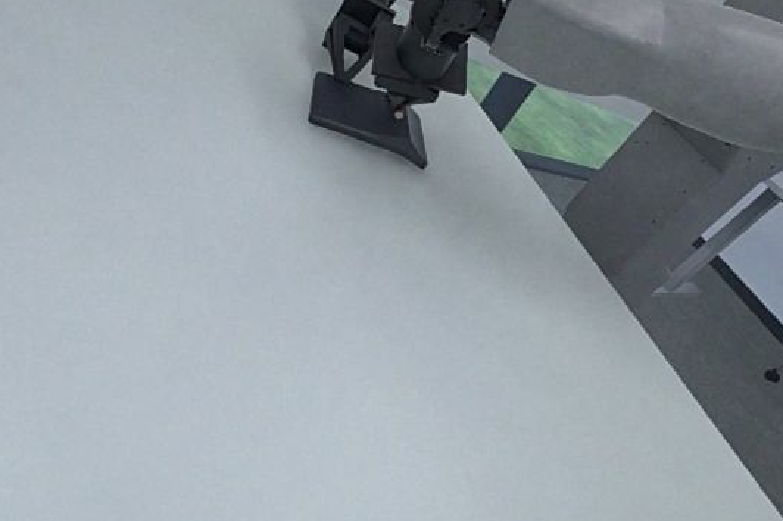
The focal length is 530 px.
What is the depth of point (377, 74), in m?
0.541
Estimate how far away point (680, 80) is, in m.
0.432
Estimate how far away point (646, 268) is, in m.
1.057
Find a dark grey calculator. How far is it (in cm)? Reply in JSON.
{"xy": [352, 118], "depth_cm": 62.6}
